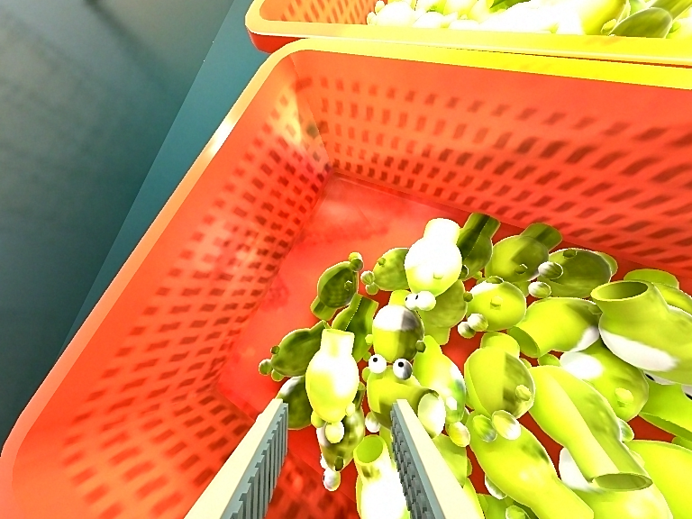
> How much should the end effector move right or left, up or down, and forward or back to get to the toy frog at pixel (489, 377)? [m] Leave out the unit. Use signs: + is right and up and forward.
0.077, 0.011, 0.019
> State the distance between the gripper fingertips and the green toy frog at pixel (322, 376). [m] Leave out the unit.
0.028
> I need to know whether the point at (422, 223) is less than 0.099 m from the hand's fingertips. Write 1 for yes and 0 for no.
0
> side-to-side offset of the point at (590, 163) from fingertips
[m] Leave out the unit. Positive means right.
0.131
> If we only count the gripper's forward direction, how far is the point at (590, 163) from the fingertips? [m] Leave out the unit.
0.009
